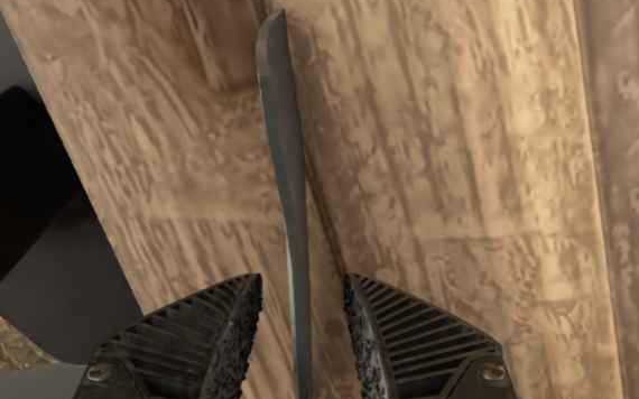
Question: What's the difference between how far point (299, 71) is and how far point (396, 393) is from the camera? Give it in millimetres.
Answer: Point (299, 71) is 73 mm farther back.

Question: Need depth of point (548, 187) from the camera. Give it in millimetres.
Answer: I'd estimate 219 mm.

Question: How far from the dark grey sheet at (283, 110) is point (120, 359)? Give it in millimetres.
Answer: Close to 73 mm.

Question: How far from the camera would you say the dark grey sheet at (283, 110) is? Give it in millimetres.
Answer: 177 mm, roughly.

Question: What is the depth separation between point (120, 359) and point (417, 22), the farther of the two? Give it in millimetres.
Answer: Close to 57 mm.

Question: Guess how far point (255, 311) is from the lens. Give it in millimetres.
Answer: Roughly 176 mm.

